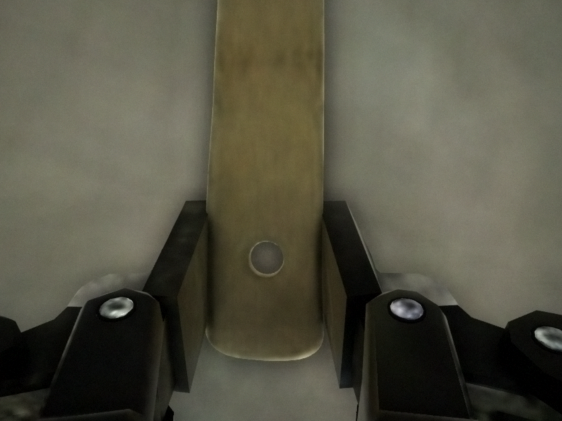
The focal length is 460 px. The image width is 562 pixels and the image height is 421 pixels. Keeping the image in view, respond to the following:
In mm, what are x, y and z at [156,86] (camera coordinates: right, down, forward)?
(-35, -35, 129)

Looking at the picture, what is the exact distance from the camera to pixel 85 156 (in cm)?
12.8

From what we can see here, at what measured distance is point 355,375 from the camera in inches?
3.15

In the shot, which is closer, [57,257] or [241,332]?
[241,332]

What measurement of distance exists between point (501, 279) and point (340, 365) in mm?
72

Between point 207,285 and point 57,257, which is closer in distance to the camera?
point 207,285

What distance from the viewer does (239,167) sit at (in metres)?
0.101

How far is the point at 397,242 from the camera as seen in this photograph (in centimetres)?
13.1

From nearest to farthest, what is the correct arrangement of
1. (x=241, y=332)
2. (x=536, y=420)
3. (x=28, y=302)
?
1. (x=536, y=420)
2. (x=241, y=332)
3. (x=28, y=302)

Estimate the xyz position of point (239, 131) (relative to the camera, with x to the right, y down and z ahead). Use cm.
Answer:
(-0.9, -1.7, 10.1)

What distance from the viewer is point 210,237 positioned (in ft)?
0.330

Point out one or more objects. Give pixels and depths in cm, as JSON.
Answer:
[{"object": "wooden spatula", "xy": [264, 180], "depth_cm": 10.0}]

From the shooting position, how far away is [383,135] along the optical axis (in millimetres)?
131

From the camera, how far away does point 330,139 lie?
5.15 inches

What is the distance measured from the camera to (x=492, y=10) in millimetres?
133

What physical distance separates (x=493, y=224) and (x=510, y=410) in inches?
3.07

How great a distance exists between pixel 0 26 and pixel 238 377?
0.119 metres

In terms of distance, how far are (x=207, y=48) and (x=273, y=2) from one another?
0.034 meters
